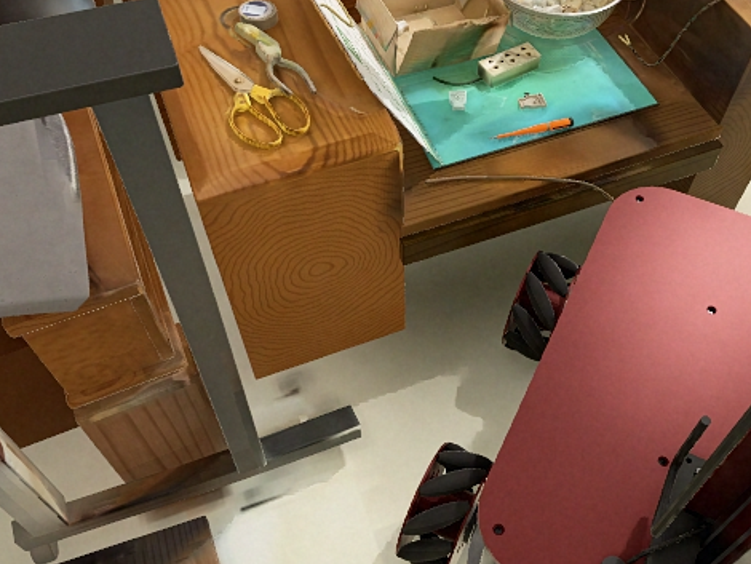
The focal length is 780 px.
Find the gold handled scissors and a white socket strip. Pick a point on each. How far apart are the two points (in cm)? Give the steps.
Gold handled scissors: at (237, 83), depth ≈ 105.0 cm
White socket strip: at (523, 63), depth ≈ 130.2 cm
Offset in the image plane ≈ 43.1 cm
Depth offset = 130.2 − 105.0 = 25.2 cm
Distance = √(offset in the image plane² + depth offset²) = √(43.1² + 25.2²) = 49.9 cm
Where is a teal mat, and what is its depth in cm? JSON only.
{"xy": [563, 79], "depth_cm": 131.8}
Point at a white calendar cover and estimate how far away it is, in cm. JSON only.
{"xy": [360, 58], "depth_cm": 108.2}
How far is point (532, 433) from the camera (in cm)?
90.7
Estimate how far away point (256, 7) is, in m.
1.131
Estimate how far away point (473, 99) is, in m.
1.289
